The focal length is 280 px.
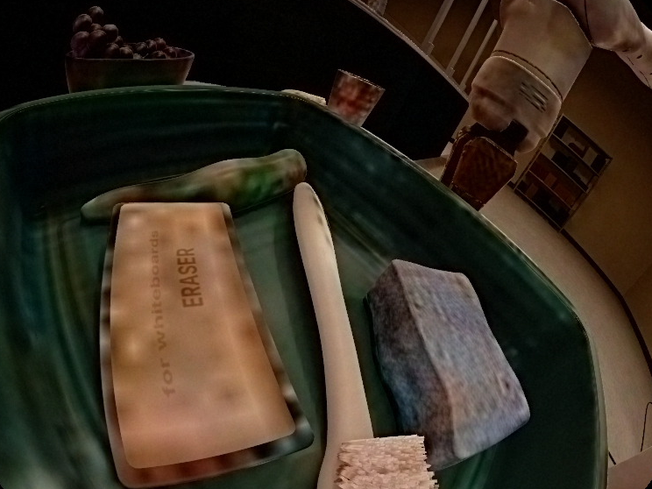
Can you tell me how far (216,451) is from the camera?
59 mm

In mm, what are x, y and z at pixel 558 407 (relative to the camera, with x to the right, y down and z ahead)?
(136, 94, 101)

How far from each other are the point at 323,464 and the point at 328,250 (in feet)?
0.351

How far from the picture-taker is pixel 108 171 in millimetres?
146

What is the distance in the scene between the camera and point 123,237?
0.320 ft

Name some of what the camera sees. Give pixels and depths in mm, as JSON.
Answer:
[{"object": "blue grey sponge", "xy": [426, 310], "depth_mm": 128}]

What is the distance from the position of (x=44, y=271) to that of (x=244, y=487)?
14.4cm

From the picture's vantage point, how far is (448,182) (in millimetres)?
287

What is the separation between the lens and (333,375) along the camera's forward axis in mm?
109

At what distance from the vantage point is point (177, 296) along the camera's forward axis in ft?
0.299

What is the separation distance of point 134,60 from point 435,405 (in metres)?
0.293

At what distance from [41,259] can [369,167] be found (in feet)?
0.783

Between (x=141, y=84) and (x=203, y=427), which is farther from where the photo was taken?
(x=141, y=84)

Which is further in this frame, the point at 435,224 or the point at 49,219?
the point at 435,224

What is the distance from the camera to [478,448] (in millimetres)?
78

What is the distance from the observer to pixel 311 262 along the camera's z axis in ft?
0.474

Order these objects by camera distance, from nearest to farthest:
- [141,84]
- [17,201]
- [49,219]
1. [17,201]
2. [49,219]
3. [141,84]

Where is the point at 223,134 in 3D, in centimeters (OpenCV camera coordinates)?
(-8.4, -9.0, 20.5)
